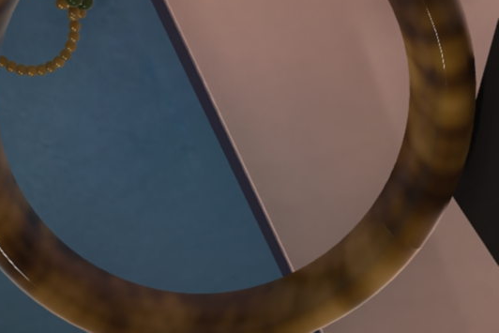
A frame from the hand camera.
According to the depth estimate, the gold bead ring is 105 mm from the camera.
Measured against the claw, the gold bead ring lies left.
